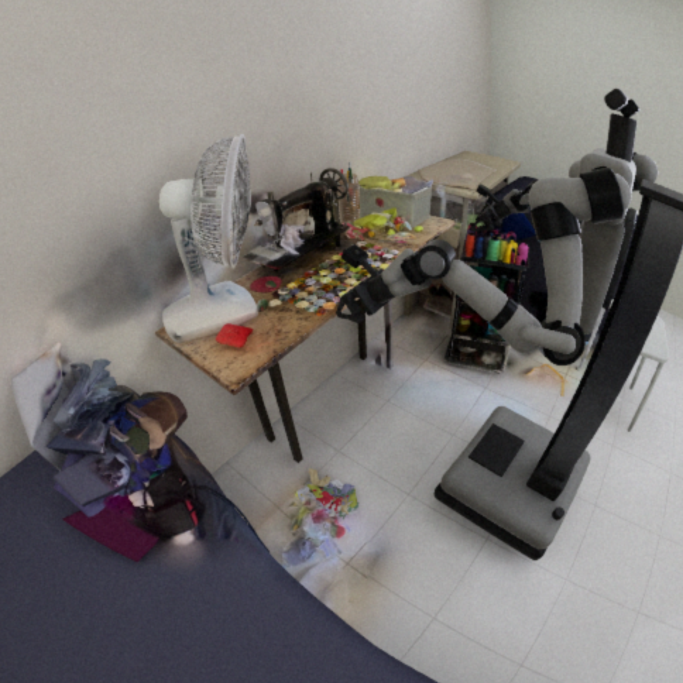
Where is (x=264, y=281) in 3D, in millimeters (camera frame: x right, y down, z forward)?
(-248, -194, 1185)

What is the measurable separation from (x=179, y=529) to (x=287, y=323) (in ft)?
1.916

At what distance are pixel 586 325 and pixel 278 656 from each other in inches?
36.36

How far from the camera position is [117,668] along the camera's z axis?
0.419m

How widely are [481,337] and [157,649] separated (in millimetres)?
1820

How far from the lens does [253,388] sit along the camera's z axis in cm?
142.2

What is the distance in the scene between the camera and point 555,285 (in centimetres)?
59.6

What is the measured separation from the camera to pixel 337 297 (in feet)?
3.523

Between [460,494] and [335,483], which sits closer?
[460,494]

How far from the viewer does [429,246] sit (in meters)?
0.637

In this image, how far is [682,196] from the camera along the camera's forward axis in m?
0.505

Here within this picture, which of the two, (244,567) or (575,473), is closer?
(244,567)

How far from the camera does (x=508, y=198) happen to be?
1.071 m

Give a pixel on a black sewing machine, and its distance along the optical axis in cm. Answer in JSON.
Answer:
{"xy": [271, 210], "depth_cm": 110.1}

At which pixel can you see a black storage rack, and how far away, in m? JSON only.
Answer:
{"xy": [496, 364], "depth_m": 1.903}

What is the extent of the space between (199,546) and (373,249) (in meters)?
1.077

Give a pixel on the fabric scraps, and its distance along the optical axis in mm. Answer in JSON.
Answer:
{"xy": [301, 551], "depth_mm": 1229}

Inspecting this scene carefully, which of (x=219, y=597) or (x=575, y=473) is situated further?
(x=575, y=473)

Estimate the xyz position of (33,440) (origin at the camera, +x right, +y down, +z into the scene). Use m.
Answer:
(-0.731, 0.237, 0.660)

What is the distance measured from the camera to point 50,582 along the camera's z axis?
0.532 metres

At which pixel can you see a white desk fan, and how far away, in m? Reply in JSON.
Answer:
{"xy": [222, 302], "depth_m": 1.018}
